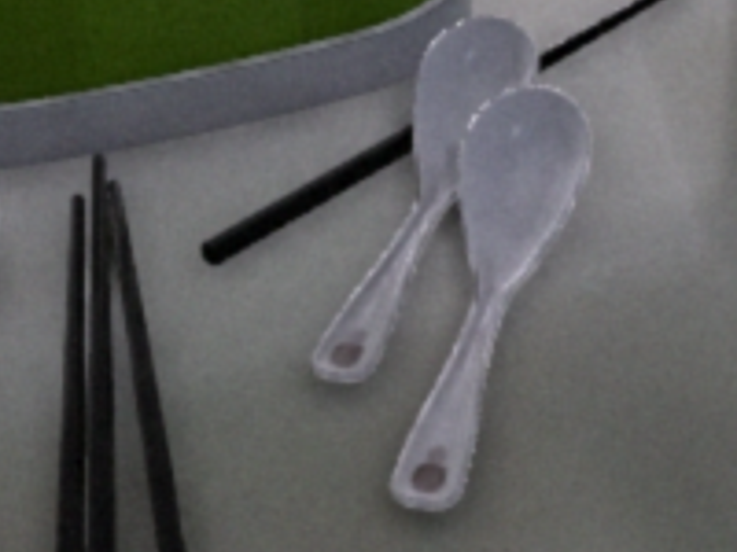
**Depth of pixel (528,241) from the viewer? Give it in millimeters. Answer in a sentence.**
The image puts pixel (528,241) at a depth of 476 millimetres.

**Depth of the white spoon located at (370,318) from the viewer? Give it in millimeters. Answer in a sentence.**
The image puts the white spoon located at (370,318) at a depth of 448 millimetres.

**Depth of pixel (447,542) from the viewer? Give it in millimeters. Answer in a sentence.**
The image puts pixel (447,542) at a depth of 385 millimetres.

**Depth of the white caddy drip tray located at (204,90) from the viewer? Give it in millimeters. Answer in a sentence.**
The image puts the white caddy drip tray located at (204,90) at a depth of 538 millimetres.

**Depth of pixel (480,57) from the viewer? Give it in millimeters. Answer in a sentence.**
The image puts pixel (480,57) at a depth of 537 millimetres.

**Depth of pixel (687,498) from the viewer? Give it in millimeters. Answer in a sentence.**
The image puts pixel (687,498) at a depth of 392 millimetres.

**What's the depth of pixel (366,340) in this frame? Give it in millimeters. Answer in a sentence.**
Pixel (366,340) appears at a camera distance of 439 millimetres.

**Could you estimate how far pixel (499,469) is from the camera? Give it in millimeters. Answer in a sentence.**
The image puts pixel (499,469) at a depth of 405 millimetres.

